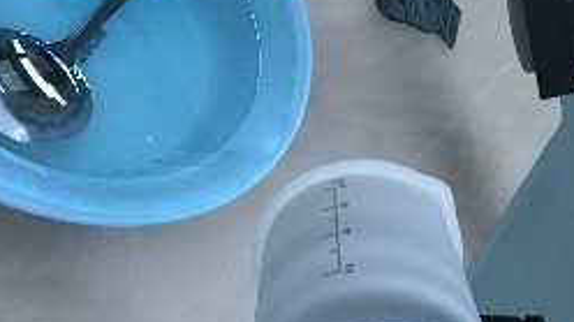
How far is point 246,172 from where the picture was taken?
0.984ft

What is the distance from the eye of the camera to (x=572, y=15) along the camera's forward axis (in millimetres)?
290

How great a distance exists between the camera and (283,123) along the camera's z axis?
32.6 cm

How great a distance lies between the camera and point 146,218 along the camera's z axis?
25.9 centimetres

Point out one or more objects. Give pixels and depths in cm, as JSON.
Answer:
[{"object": "grey knitted glove", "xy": [424, 12], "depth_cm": 57.9}]

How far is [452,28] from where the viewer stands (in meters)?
0.612

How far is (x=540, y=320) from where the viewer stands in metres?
0.588
